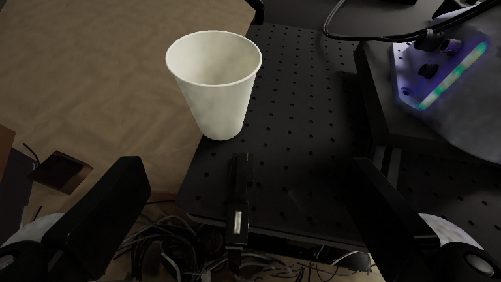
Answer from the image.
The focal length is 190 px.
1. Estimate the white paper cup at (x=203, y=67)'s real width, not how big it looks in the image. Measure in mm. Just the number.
85
